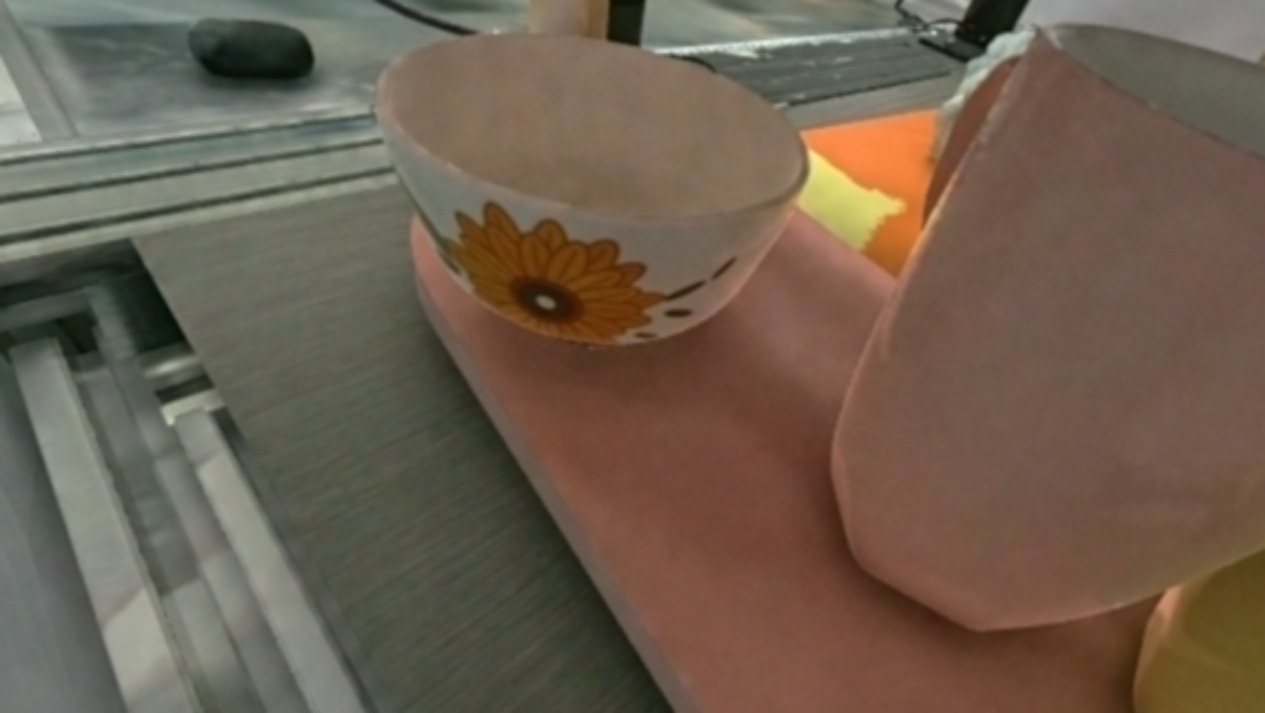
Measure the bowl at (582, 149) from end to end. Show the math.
Real size ~ 9.4 cm
Edges: (377, 119), (767, 249)
Apparent size = sqrt((767 - 377)**2 + (249 - 119)**2) = 411 px
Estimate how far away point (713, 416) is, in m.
0.174
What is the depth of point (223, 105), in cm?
30.2
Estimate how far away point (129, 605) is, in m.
0.170
